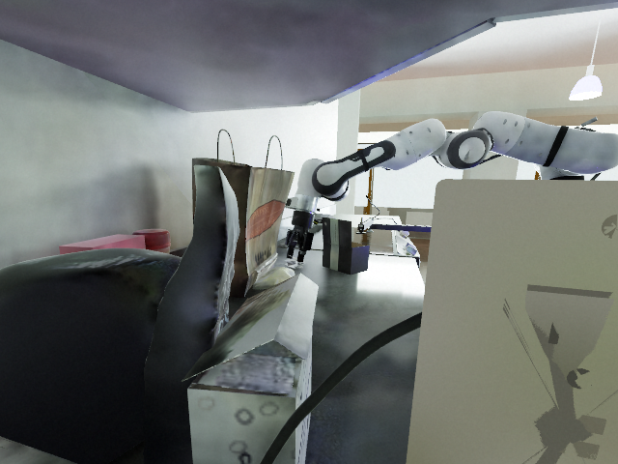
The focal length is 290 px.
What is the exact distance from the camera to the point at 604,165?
76.4cm

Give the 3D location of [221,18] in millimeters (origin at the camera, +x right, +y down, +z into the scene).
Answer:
(-105, -253, 362)

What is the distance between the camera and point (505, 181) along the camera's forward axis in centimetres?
6.3

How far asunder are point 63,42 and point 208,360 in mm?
510

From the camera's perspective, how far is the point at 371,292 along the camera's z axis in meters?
0.748

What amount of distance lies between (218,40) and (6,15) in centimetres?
24.6

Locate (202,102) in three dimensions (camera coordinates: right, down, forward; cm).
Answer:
(-25.8, -30.7, 71.8)

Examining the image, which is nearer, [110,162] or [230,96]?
[110,162]

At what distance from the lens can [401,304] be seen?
2.214 ft

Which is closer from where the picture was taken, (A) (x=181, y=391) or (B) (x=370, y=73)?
(A) (x=181, y=391)

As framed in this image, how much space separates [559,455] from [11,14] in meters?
0.595

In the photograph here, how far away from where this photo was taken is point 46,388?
230 mm

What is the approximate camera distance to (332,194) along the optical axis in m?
0.895

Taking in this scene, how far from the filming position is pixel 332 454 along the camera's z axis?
0.919 ft

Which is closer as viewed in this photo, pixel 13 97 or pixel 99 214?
pixel 13 97

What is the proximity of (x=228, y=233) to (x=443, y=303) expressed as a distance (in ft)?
0.568

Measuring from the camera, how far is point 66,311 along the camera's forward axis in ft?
0.795
